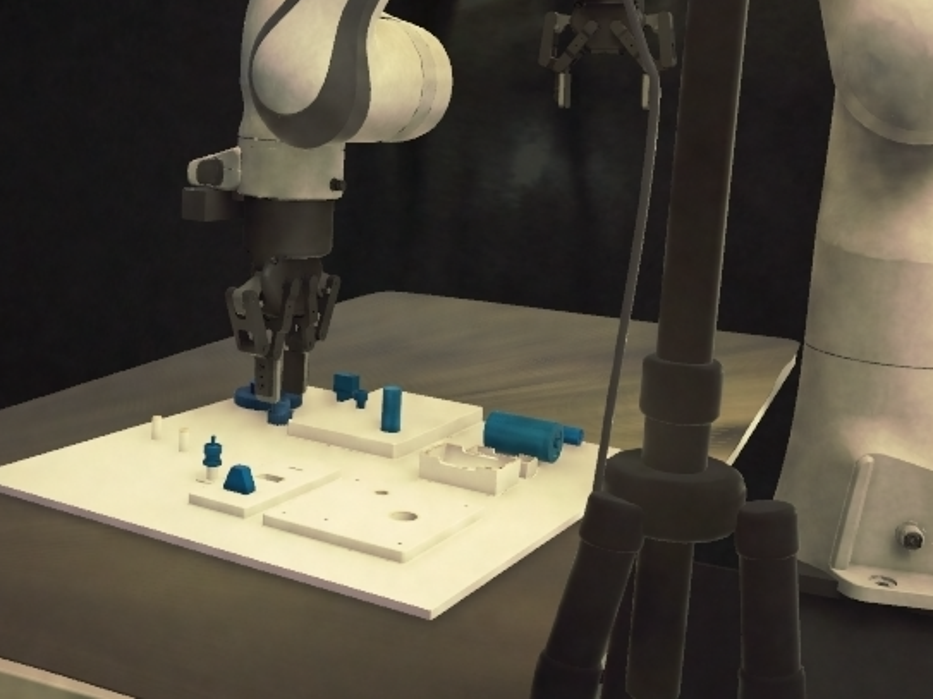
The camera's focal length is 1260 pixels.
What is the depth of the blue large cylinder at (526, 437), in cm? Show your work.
Actual span ≈ 6.5 cm
Edge pixels: (484, 429), (563, 444)
Span in pixels = √((563 − 484)² + (444 − 429)²) = 80 px
Depth = focal length × actual span / span in pixels = 1260 × 6.5 / 80 = 102.4 cm
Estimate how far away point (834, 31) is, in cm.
74.8
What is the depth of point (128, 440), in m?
1.007
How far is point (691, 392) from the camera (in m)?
0.496
